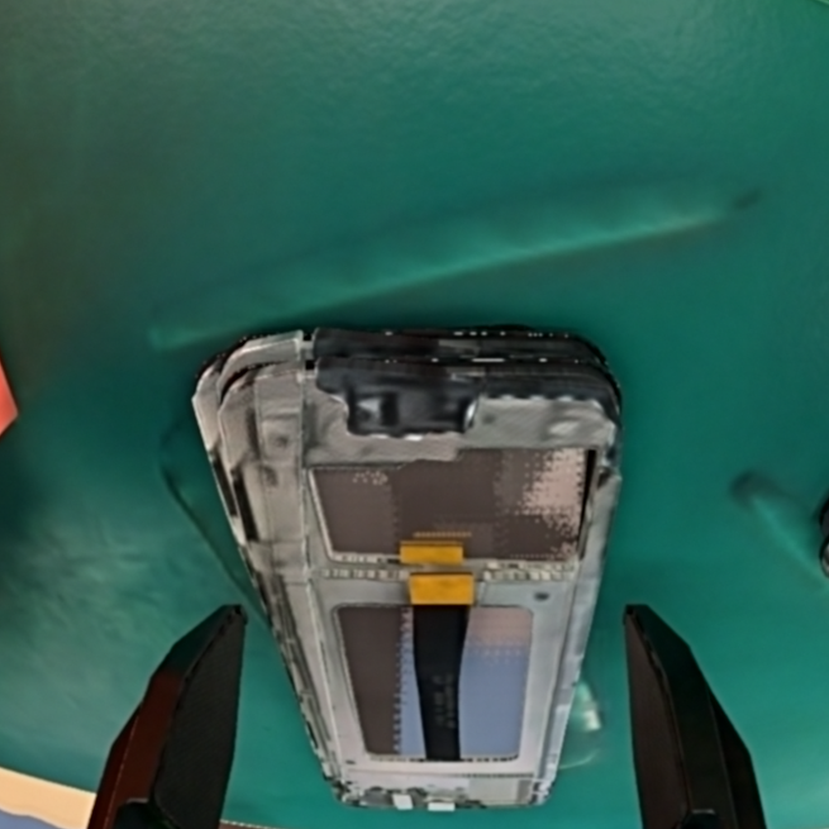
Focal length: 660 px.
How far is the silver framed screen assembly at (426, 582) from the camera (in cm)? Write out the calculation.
Real size ≈ 7.3 cm
Edges: (257, 584), (599, 581)
Apparent size = √((599 − 257)² + (584 − 581)²) = 342 px
Distance = focal length × real size ÷ apparent size = 660 × 7.3 ÷ 342 = 14.1 cm
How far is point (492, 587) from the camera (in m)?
0.139
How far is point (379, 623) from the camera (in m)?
0.147
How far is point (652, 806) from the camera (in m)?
0.107
